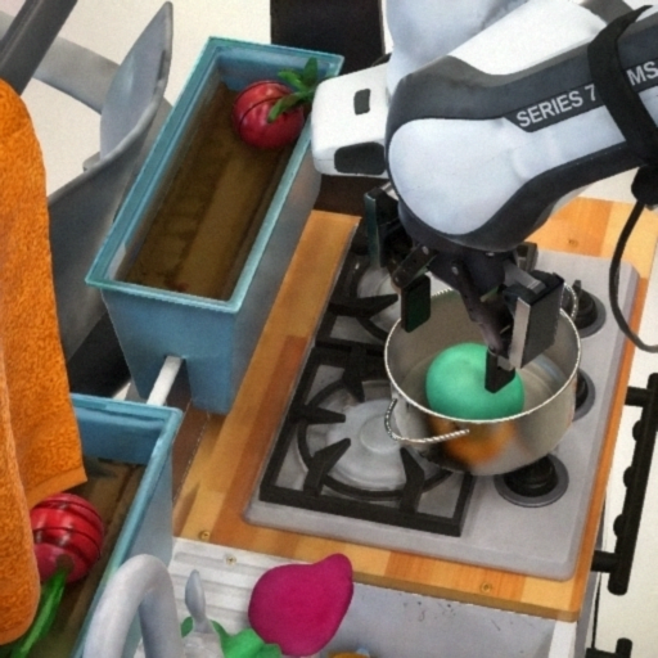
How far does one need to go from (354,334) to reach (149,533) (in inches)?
12.25

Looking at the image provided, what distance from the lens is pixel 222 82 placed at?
1.368 m

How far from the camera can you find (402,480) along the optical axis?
126.4 cm

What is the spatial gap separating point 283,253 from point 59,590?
0.361m

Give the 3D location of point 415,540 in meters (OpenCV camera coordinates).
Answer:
(0.057, 0.138, 1.236)

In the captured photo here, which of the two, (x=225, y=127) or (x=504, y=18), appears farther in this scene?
(x=225, y=127)

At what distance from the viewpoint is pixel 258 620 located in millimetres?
1175

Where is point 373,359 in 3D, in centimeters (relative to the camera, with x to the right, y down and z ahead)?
(3.1, 2.1, 133.2)

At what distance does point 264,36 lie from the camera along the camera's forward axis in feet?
8.542

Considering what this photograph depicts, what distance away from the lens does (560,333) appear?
4.136ft

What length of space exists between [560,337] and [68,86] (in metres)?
0.471

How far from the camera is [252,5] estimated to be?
265.6 centimetres

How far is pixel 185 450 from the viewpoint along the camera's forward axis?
4.210ft

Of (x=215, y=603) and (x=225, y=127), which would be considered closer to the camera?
(x=215, y=603)

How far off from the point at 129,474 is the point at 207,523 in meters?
0.149

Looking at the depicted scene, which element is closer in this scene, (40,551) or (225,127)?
(40,551)

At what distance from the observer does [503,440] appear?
1.202 m

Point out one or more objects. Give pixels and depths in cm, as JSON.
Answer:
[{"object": "red toy", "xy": [253, 124], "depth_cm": 131.8}, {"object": "pink plush toy", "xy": [324, 594], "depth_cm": 117.9}, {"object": "gray faucet spout", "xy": [118, 602], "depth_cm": 95.3}]
